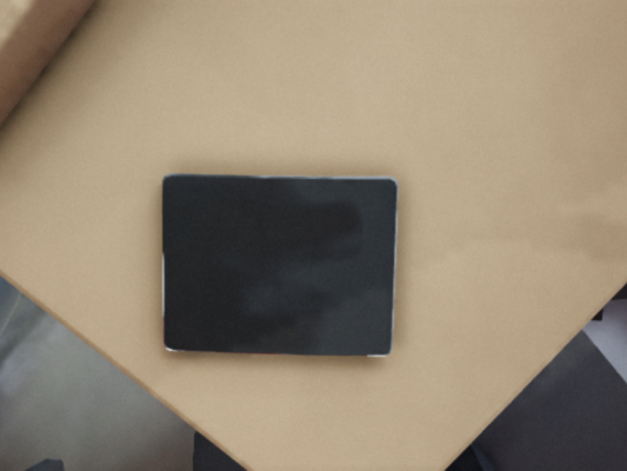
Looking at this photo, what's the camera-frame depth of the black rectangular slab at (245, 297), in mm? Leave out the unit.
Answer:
180
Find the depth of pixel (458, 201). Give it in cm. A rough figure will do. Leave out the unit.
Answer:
18
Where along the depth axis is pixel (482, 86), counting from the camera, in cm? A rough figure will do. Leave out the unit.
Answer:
17
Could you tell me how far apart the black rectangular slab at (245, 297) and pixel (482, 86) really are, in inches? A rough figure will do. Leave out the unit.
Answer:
4
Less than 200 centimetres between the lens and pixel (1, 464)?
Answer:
Yes
